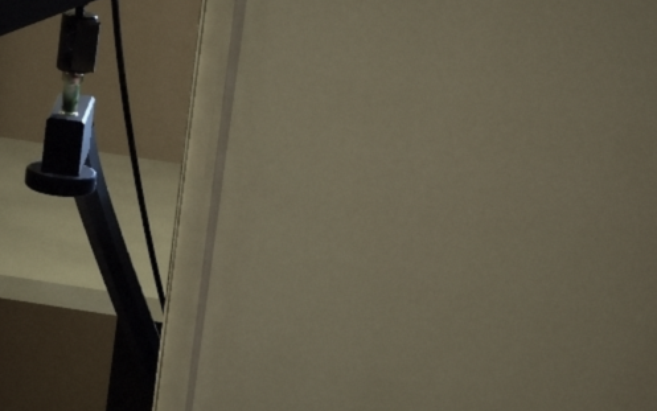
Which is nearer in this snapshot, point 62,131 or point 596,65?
point 596,65

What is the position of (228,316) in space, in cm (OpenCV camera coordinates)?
(-2.7, 3.0, 75.9)

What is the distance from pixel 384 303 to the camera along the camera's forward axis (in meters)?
0.759

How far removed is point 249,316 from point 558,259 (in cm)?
8.4

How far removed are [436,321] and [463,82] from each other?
0.065 meters

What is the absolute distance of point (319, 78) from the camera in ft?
2.446

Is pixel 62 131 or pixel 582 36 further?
pixel 62 131

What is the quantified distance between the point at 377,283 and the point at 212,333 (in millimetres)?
46

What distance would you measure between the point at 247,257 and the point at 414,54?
2.75 inches

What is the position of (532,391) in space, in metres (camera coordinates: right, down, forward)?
(0.055, 0.050, 0.766)

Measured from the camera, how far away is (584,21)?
744 millimetres

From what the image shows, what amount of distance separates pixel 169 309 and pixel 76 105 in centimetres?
73.3

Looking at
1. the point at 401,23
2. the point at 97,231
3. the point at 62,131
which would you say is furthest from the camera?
the point at 97,231

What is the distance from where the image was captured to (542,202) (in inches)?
29.69

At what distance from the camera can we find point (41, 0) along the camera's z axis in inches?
56.89

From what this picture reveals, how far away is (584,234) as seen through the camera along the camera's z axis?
2.482 feet

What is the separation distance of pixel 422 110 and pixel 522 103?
0.026 meters

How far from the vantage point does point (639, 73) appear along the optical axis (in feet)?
2.451

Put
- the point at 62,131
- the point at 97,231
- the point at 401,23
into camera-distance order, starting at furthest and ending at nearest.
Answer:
the point at 97,231 → the point at 62,131 → the point at 401,23

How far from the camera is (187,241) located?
2.500 feet

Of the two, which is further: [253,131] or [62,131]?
[62,131]

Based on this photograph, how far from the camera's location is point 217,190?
2.470ft

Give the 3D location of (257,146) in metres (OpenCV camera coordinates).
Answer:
(-0.019, -0.016, 0.749)
